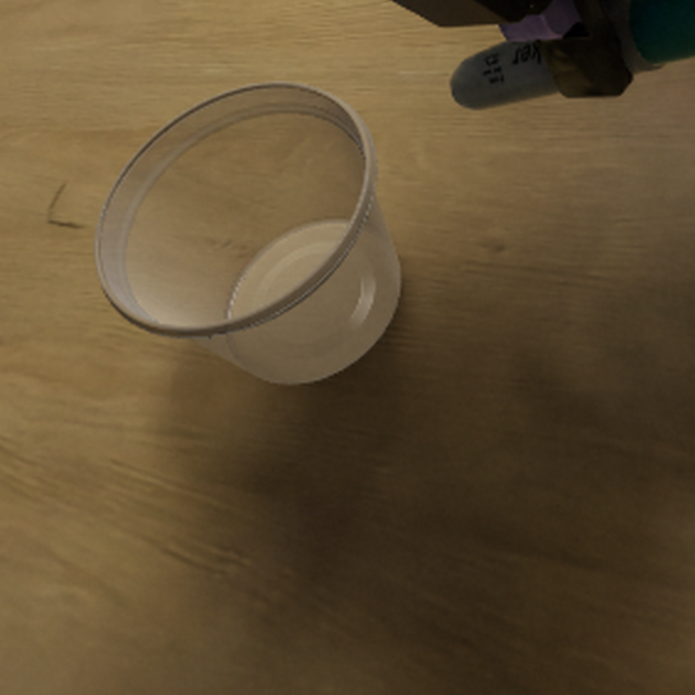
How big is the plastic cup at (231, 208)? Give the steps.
Real span ≈ 12.1 cm
Edges: (125, 165), (399, 278)
Span in the image = √((399 - 125)² + (278 - 165)²) = 296 px
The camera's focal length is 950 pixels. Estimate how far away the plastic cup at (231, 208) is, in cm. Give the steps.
Distance = focal length · real span / span in the image = 950 · 12.1 / 296 = 38.8 cm
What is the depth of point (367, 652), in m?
0.330
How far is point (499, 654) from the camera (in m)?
0.315
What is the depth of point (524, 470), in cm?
34.6
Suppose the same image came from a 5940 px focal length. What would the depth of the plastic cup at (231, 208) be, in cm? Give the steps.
Distance = focal length · real span / span in the image = 5940 · 12.1 / 296 = 242.8 cm
